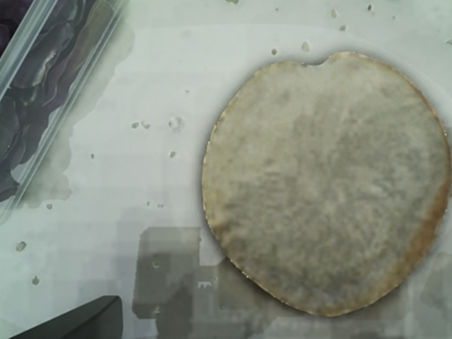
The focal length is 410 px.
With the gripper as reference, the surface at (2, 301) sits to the left.
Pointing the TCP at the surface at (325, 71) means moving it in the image up.
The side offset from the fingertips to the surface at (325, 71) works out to 1.5 cm right.
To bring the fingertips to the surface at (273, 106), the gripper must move 0.4 cm left, 5.0 cm up and 6.1 cm forward.
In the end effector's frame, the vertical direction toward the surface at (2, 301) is down.
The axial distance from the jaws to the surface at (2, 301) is 5.2 cm.
